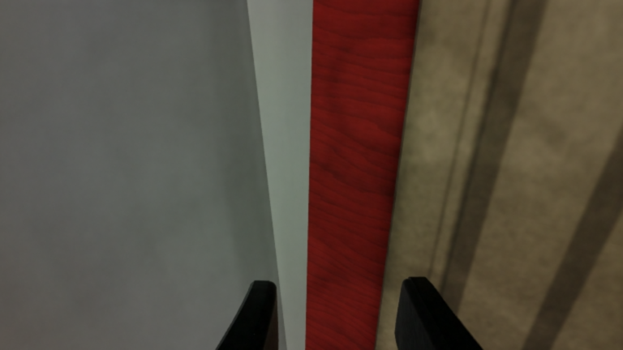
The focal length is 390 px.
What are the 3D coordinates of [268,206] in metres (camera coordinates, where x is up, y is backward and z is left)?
(-0.027, -0.333, 0.036)

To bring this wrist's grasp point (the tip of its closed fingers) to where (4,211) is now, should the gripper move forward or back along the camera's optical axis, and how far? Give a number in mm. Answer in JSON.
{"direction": "forward", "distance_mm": 49}

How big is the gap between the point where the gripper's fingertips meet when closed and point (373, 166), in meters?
0.04

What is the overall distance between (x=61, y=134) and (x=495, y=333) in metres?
0.18

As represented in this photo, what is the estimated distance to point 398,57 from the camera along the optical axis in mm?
100

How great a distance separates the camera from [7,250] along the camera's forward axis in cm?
16.0

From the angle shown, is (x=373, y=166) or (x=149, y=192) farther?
(x=149, y=192)

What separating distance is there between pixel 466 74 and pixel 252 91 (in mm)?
208

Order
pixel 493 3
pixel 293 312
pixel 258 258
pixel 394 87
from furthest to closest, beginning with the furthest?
pixel 293 312
pixel 258 258
pixel 394 87
pixel 493 3

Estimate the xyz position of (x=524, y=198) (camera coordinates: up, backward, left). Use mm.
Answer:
(-6, -96, -52)

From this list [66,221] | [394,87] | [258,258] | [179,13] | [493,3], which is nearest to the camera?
[493,3]

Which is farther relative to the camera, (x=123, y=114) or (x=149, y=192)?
(x=149, y=192)

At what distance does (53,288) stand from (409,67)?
0.604ft

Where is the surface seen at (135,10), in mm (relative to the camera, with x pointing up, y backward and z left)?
(78, -186, 84)

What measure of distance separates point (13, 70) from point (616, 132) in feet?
0.63

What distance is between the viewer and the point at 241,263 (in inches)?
12.42

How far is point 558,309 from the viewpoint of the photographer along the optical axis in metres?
0.11

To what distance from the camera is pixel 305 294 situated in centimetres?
33.9

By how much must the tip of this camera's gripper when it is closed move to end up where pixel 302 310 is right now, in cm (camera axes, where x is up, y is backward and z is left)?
(-8.5, -24.5, 1.5)

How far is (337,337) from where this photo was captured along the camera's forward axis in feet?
0.56

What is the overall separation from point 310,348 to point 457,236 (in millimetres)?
107

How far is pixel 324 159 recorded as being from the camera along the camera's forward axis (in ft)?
0.42

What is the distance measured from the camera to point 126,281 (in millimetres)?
217

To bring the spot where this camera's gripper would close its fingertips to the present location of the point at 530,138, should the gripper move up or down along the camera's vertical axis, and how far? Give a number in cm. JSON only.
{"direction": "up", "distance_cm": 4.6}

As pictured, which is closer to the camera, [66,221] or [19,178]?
[19,178]

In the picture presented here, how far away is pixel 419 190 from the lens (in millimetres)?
110
